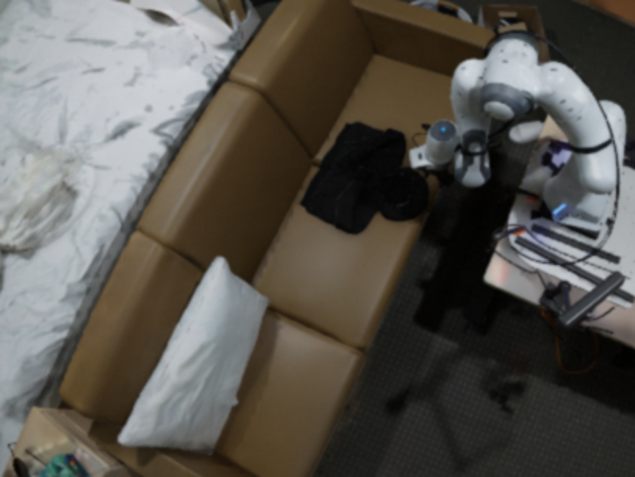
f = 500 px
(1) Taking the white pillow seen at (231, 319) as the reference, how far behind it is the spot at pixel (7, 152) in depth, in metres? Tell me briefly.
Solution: Around 0.41 metres, I think.
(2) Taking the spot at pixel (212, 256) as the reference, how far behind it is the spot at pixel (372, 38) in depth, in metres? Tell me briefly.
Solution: Around 0.38 metres, I think.
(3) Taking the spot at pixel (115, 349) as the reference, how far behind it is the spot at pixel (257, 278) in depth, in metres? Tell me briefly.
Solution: Around 0.45 metres, I think.
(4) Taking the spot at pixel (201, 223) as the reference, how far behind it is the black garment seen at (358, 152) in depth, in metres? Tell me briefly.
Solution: Around 0.33 metres, I think.
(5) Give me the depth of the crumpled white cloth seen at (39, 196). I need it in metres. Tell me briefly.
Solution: I'd say 1.77 metres.
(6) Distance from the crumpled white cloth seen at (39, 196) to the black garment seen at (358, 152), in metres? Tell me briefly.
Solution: Roughly 1.26 metres in a straight line.
